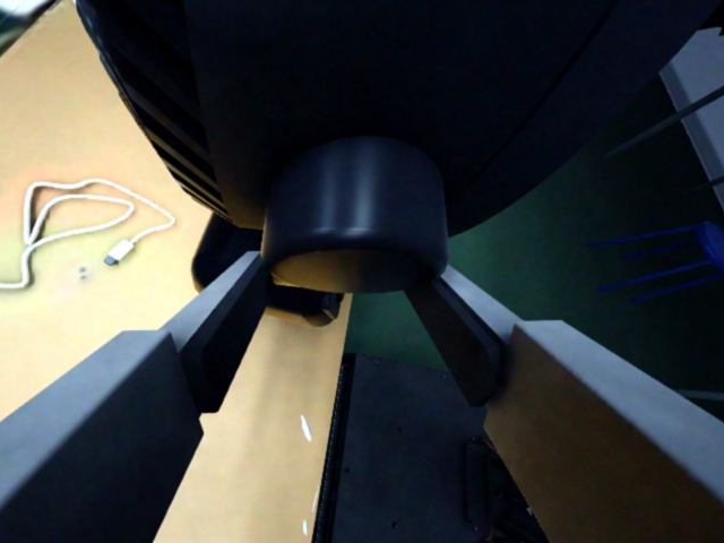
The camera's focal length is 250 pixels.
Along the optical axis, what's the offset from the surface at (x=149, y=257) to the surface at (x=514, y=282)?
~1.326 m
Is the white charging cable @ (x=111, y=259) nearer the camera than the surface at (x=528, y=227), or is it the reverse?
the white charging cable @ (x=111, y=259)
Find the distance between the surface at (x=55, y=345) and the camera.
~0.167 m
So how far away from us is the surface at (x=389, y=328) in this picture?
~1.133 m
Give the depth of the surface at (x=3, y=25) relative to the camera.
~0.215 m
Estimate how far from the lens the surface at (x=513, y=267) is.
~1.570 m
Give the 3D distance separating the surface at (x=55, y=345) and the surface at (x=513, y=267).
~1.774 m
